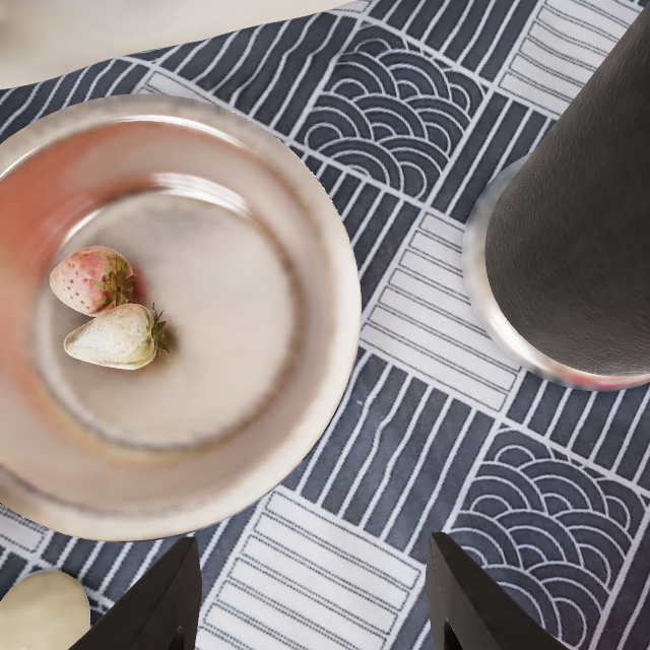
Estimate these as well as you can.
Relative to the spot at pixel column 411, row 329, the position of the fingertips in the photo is lower.
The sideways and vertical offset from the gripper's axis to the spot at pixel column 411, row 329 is 1.8 inches to the right and 0.8 inches down.
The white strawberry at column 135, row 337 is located 5.9 inches from the end effector's fingertips.
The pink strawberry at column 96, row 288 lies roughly 6.6 inches from the fingertips.
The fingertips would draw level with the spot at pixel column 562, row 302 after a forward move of 4.0 inches.
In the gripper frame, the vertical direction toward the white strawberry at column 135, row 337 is down.
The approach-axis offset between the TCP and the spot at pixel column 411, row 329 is 6.2 inches.
